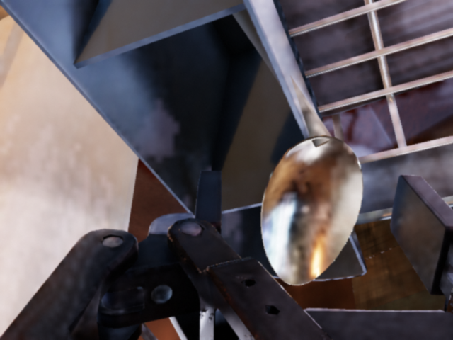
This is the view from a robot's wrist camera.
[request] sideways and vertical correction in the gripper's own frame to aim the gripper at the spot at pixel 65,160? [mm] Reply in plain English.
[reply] To line the gripper up with the spot at pixel 65,160 in its own frame, it should move 103 millimetres left and 13 millimetres down.
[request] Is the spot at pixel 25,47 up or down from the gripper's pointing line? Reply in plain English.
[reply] To aim directly at the spot at pixel 25,47, the end effector must shift, in its own frame, up.
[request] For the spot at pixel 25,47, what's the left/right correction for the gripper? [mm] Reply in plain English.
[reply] Taken left-right from the claw, the spot at pixel 25,47 is located 135 millimetres left.
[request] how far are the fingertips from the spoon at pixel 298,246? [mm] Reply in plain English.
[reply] Straight-line range from the fingertips to the spoon: 29 millimetres.
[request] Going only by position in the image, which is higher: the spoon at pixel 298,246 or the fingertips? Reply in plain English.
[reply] The fingertips are higher in the image.
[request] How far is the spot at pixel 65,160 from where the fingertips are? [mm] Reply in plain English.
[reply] The gap between the jaw tips and the spot at pixel 65,160 is about 124 millimetres.
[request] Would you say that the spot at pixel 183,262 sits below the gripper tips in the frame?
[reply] Yes.
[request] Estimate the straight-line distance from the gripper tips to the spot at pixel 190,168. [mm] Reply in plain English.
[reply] Straight-line range from the fingertips to the spot at pixel 190,168: 56 millimetres.
